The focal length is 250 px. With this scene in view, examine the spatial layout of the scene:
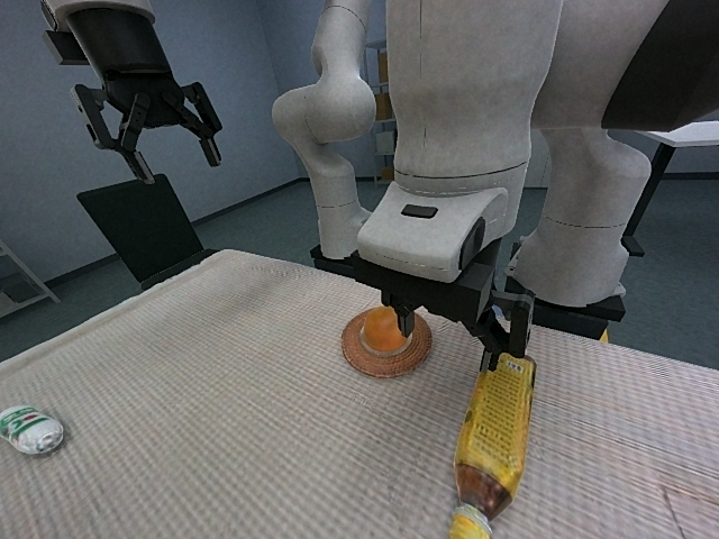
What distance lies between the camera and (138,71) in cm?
28.2

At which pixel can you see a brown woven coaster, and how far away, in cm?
(425, 339), 42.3 cm

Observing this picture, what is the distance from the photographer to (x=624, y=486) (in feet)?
0.812

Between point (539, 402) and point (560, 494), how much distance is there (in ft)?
0.317

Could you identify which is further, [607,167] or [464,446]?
[607,167]

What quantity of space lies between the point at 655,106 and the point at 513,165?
0.080 meters

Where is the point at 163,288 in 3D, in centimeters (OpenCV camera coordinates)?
(-54.6, 5.2, 69.7)

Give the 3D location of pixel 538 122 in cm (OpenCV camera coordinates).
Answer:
(13.2, -10.8, 18.4)

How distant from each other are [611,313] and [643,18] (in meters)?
0.446

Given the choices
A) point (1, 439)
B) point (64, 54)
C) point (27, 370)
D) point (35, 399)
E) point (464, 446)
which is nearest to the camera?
point (464, 446)

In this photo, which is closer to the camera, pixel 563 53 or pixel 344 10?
pixel 563 53

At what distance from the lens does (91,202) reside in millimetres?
1171

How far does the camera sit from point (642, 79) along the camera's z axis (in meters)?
0.132

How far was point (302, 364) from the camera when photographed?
420mm

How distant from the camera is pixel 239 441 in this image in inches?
12.94

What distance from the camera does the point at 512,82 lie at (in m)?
0.119

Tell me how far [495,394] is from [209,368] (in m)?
0.444

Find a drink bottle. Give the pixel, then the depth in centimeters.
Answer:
(488, 454), 23.6 centimeters

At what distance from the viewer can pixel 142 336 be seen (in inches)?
21.03
